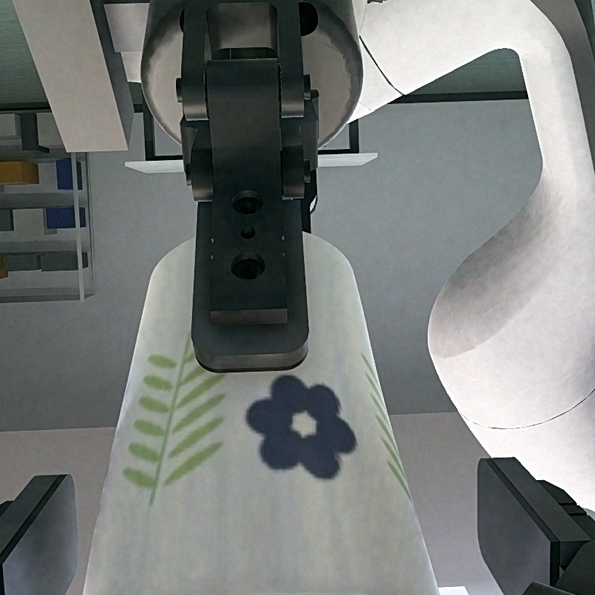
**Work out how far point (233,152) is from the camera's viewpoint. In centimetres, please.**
13.8 centimetres

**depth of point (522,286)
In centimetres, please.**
39.4 centimetres

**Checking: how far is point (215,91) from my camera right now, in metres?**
0.130 metres

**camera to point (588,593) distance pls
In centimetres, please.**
9.3 centimetres

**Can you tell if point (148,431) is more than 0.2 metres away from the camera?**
no

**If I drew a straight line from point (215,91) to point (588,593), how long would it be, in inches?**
4.1 inches

